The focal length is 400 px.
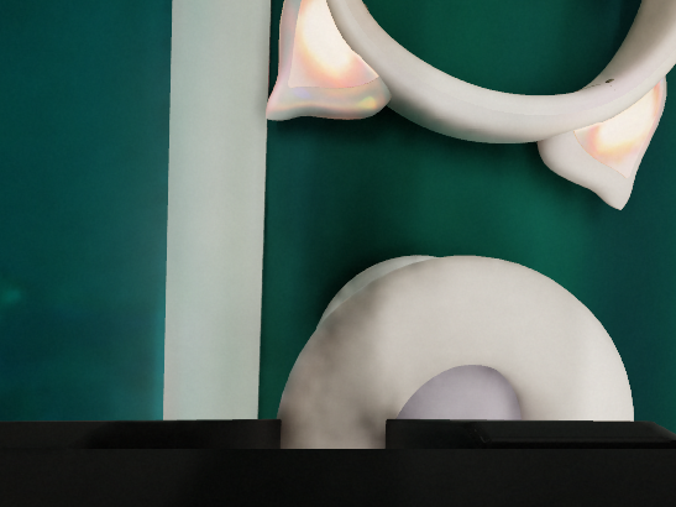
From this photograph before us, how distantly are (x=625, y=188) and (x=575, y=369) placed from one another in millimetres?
111

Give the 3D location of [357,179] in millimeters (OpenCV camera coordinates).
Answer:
(9, -33, 182)

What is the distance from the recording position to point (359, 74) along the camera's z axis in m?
0.15

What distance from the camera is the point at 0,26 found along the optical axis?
0.526 ft

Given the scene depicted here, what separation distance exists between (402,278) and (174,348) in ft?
0.37

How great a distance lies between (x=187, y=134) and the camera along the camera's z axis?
0.17 meters

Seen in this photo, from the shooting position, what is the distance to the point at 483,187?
0.623ft

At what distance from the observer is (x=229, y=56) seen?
0.17 metres

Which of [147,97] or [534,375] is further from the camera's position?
[147,97]

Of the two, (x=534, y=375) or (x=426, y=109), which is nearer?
(x=534, y=375)

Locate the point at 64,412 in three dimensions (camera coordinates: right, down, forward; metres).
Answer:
(-0.106, 0.062, 0.161)

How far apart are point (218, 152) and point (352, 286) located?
7.7 centimetres

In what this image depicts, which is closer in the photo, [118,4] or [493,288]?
[493,288]

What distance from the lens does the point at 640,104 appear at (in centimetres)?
15.7

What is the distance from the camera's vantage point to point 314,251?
0.590 feet

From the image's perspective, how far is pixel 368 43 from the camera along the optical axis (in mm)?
148

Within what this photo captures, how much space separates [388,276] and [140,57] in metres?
0.14
